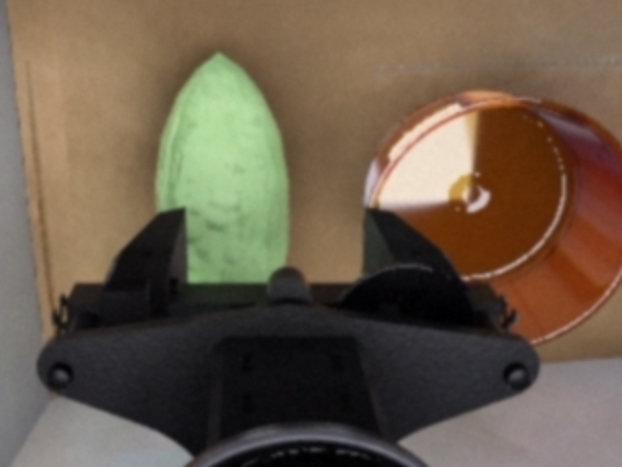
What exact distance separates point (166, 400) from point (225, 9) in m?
0.14

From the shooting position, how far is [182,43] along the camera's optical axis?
0.783ft

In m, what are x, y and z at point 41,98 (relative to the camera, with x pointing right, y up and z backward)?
(-0.092, 0.046, -0.236)

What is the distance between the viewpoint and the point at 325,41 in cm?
24.5

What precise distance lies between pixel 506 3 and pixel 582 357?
0.484 ft

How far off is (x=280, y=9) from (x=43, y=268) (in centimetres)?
12.3

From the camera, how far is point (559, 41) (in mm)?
246

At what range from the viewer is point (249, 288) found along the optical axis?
0.16 meters

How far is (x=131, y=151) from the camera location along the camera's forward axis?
25.0cm

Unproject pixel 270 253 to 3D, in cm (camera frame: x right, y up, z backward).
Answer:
(-1.3, -0.6, -22.9)

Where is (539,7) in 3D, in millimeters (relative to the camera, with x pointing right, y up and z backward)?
(75, 76, -241)

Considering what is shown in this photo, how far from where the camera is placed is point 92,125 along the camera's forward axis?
0.24 meters

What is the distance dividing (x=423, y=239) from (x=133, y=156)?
4.70 inches

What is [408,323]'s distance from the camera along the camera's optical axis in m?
0.14

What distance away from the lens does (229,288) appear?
0.16 m

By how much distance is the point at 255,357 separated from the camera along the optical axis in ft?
0.43
